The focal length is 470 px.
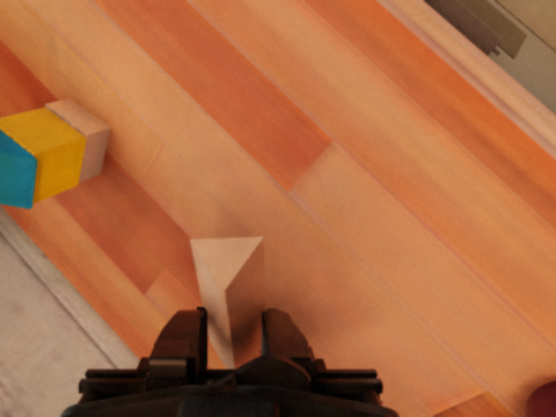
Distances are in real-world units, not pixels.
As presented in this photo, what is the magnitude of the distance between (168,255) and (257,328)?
0.229 feet

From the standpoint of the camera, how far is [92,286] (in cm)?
28.8

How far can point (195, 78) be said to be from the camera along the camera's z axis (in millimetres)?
195

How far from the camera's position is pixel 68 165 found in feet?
0.709

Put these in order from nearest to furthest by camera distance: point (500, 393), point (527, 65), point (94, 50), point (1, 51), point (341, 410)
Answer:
1. point (341, 410)
2. point (500, 393)
3. point (94, 50)
4. point (1, 51)
5. point (527, 65)

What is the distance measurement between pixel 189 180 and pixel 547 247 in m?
0.143

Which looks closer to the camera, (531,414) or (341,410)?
(341,410)

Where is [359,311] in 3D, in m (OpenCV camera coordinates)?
(0.034, 0.043, 0.201)

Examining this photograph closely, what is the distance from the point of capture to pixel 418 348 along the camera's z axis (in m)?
0.195

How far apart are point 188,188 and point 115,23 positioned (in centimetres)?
8.0

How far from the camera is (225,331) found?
0.178 meters

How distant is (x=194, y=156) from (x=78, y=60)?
77 millimetres

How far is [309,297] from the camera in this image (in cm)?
21.1

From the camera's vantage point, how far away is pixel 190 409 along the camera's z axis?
130 millimetres

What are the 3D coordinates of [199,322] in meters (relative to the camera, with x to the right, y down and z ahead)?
(-0.030, 0.044, 0.180)

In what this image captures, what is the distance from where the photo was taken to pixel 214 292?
166 millimetres

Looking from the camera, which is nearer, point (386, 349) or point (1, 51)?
point (386, 349)
